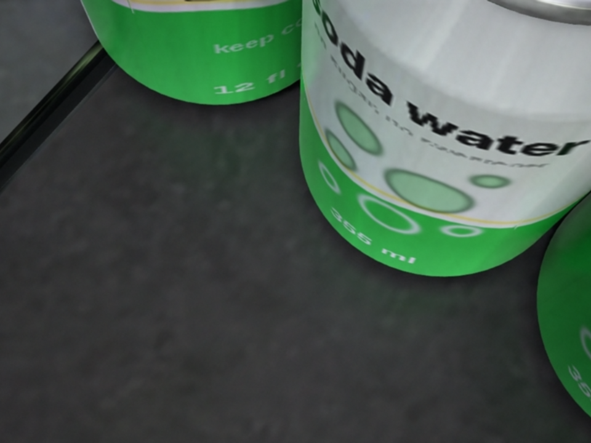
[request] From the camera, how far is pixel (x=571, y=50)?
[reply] 103 millimetres
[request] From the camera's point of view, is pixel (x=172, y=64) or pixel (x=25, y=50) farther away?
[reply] pixel (x=25, y=50)
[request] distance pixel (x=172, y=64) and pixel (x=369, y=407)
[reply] 89 millimetres
